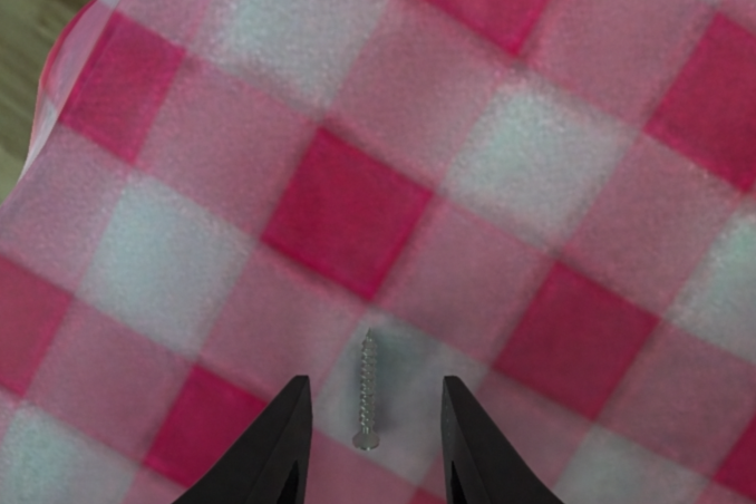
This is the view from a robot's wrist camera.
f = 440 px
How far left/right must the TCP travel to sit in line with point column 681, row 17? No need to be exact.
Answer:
Right: 7 centimeters
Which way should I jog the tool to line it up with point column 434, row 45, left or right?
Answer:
Right
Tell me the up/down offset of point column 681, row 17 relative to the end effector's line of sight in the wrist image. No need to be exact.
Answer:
Up: 7 centimeters
